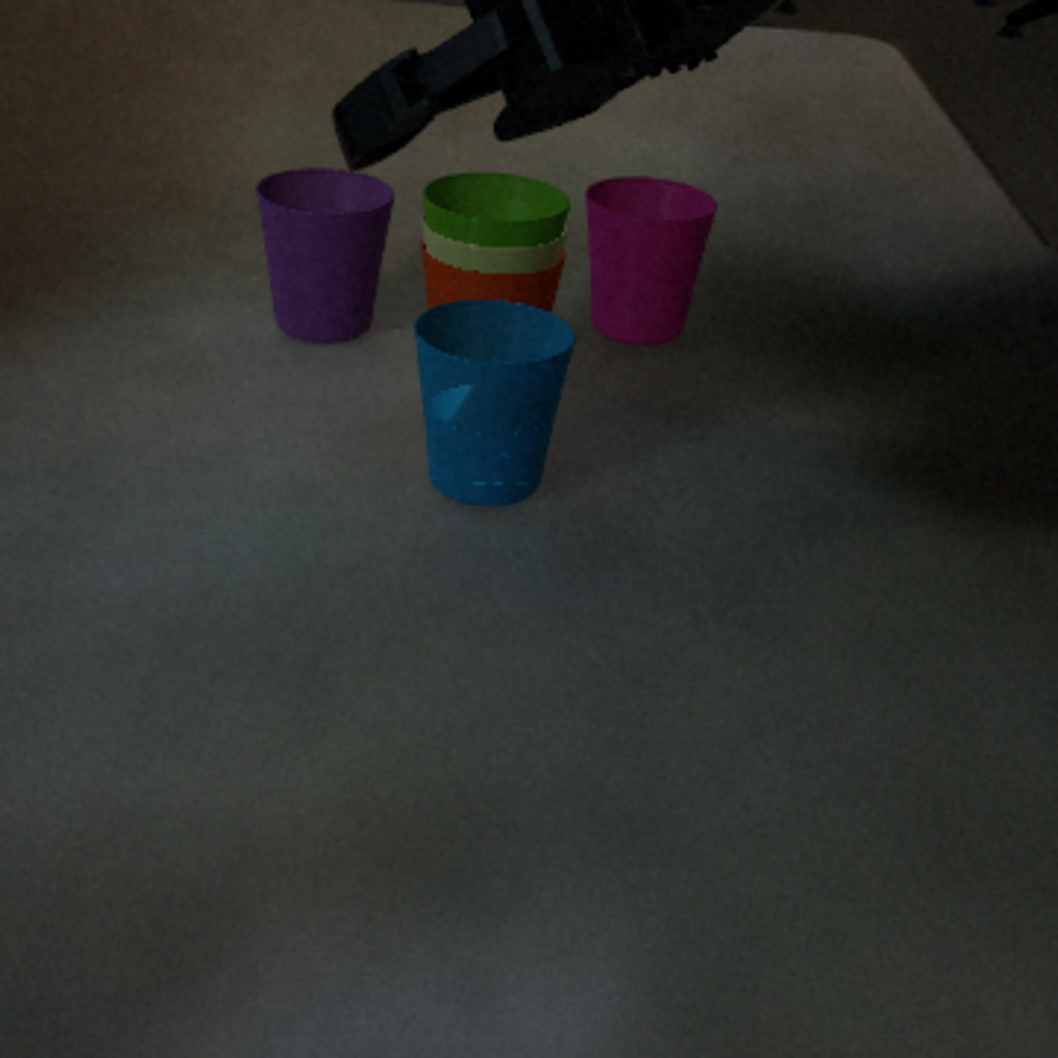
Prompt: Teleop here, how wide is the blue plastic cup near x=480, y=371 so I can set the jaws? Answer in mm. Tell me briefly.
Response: The blue plastic cup near x=480, y=371 is approximately 65 millimetres in width.

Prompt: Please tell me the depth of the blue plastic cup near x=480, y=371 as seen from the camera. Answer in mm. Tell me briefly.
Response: The distance between the lens and the blue plastic cup near x=480, y=371 is 845 millimetres.

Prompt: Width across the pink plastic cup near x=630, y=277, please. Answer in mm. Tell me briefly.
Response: The pink plastic cup near x=630, y=277 has a width of 66 millimetres.

